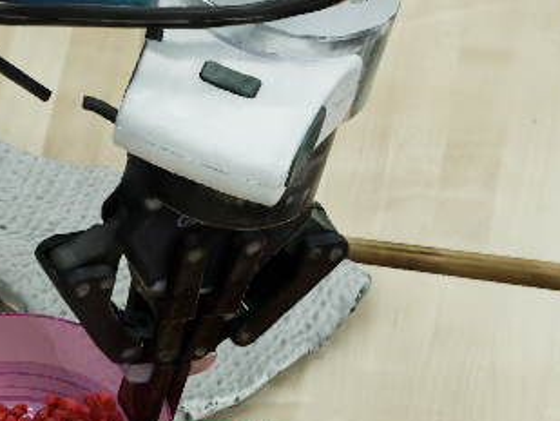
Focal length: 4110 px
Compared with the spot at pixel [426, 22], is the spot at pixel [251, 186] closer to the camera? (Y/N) Y
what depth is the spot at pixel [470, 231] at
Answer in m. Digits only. 1.87
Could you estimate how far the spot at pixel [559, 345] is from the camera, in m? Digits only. 1.82
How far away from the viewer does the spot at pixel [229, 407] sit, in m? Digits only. 1.78
